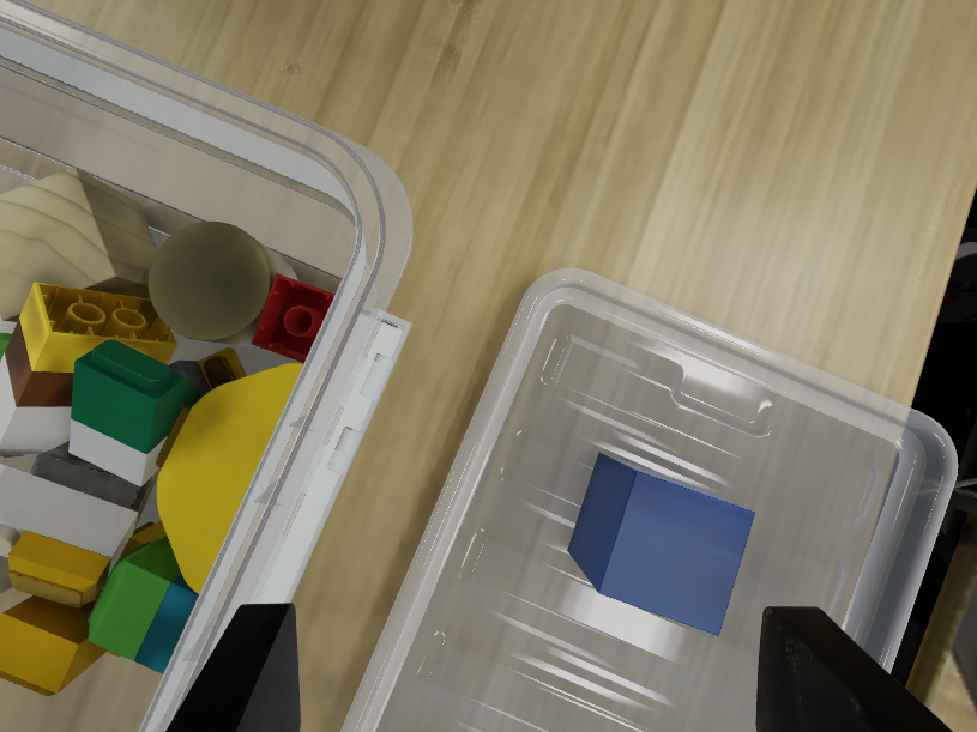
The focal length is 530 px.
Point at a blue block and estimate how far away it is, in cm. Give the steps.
Pixel: (659, 528)
Opposite edges: (636, 606), (681, 480)
Apparent span = sqrt((681 - 636)**2 + (606 - 480)**2) = 134 px
True span ~ 5.5 cm
Depth = focal length * true span / apparent span = 530 * 5.5 / 134 = 21.8 cm
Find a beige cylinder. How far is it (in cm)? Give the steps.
Pixel: (193, 294)
Opposite edges: (181, 335), (248, 233)
Apparent span = sqrt((248 - 181)**2 + (335 - 233)**2) = 122 px
True span ~ 5.1 cm
Depth = focal length * true span / apparent span = 530 * 5.1 / 122 = 22.2 cm
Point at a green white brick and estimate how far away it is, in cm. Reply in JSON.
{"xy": [118, 439], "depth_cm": 19.8}
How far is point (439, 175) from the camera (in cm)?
28.5
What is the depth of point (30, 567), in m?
0.195
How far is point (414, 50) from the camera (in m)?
0.290
